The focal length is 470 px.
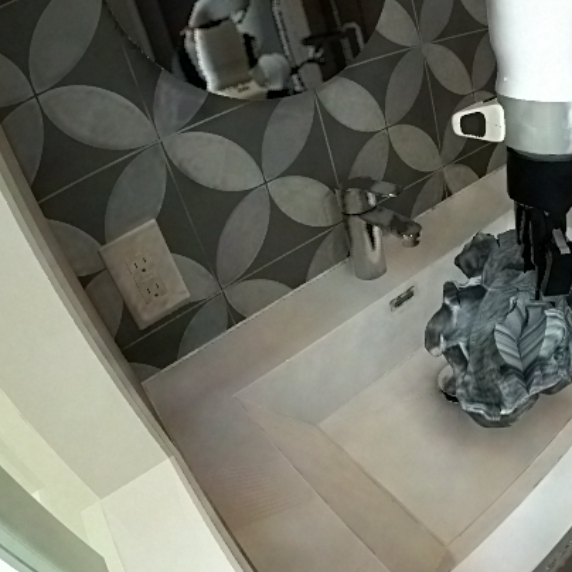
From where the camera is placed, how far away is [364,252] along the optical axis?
65.1cm

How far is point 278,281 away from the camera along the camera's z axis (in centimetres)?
68.8

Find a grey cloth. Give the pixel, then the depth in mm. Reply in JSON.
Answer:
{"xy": [525, 341], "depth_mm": 427}

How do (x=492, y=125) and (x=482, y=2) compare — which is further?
(x=482, y=2)

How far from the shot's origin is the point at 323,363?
617 millimetres

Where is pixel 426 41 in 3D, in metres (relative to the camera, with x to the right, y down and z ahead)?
(0.225, -0.399, 0.672)

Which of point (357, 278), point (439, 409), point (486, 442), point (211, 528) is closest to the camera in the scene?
point (211, 528)

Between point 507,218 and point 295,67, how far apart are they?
0.436 m

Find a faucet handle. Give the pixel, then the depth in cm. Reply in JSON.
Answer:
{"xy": [350, 196], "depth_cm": 60.3}

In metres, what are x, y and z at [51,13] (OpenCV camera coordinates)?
(-0.255, -0.295, 0.407)

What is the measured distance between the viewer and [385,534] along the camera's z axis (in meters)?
0.398

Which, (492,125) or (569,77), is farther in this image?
(492,125)

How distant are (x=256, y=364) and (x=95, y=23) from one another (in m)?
0.457

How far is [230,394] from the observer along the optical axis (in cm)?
56.3

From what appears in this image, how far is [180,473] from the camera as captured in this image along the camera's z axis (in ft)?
1.073

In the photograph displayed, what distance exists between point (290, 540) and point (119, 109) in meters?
0.483

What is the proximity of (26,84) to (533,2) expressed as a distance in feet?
1.595

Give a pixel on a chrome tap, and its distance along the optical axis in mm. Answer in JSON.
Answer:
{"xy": [371, 256], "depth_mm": 655}

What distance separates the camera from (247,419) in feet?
1.707

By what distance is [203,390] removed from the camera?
583mm
